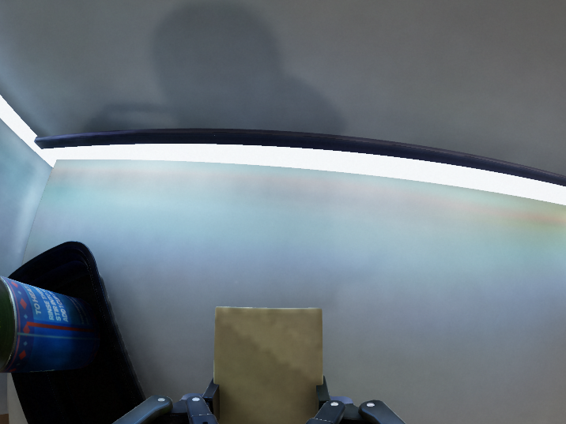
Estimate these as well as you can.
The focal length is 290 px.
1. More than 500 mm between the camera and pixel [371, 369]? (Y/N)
N
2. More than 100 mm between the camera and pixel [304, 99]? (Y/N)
Y
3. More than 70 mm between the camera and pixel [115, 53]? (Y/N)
Y
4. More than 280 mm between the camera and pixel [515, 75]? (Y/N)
N
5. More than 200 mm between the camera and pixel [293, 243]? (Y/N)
Y
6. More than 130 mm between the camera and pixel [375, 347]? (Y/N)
Y
